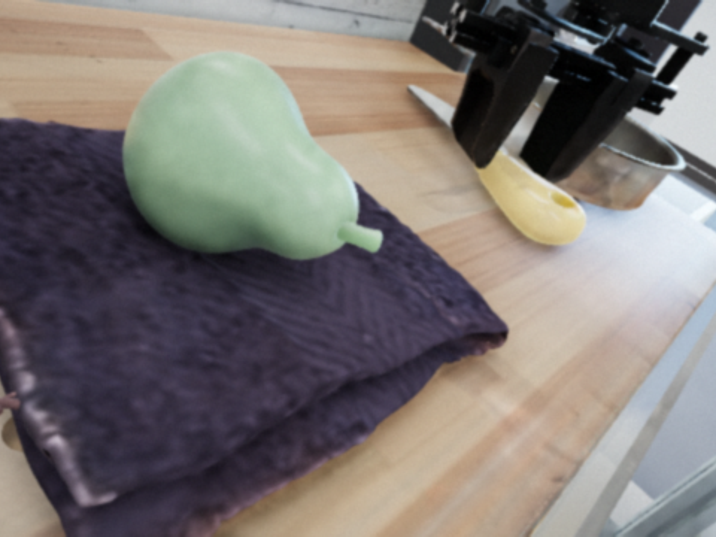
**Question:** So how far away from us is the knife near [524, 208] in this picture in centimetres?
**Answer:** 20.4

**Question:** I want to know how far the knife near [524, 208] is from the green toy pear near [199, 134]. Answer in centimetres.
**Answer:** 14.0

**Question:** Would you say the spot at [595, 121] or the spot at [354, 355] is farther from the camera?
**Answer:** spot at [595, 121]

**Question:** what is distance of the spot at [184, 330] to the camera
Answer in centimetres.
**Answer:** 9.9

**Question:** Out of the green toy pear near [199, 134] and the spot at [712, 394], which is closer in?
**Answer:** green toy pear near [199, 134]

